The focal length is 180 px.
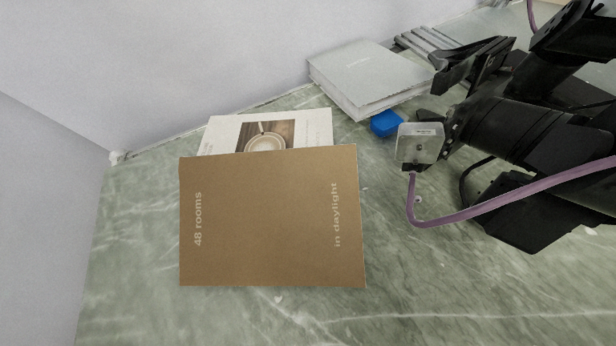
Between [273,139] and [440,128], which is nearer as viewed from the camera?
[440,128]

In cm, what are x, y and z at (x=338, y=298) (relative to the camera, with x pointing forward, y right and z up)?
(21.8, 3.7, -15.0)

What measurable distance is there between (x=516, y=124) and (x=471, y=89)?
6.0 cm

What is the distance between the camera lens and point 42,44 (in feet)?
0.816

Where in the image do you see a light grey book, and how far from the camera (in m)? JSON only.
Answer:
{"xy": [346, 74], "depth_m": 0.341}

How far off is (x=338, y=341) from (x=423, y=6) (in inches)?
26.15

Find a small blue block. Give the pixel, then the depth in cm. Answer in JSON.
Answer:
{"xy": [387, 126], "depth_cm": 30.0}

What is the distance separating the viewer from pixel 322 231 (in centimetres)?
19.7

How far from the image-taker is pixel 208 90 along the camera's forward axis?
1.260 ft

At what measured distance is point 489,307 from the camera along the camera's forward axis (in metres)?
0.198

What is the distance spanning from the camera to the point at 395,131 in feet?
1.037

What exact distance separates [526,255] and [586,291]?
0.175ft

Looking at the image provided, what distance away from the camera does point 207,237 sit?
0.211 meters

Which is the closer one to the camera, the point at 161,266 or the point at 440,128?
the point at 440,128

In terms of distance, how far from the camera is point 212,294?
23.5 centimetres

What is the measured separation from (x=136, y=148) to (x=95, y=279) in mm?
282

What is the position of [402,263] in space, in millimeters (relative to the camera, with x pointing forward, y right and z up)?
(227, 118, -114)

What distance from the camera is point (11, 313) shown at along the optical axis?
7.86 inches

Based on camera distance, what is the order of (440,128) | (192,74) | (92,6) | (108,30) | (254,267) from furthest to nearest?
(192,74)
(108,30)
(92,6)
(254,267)
(440,128)
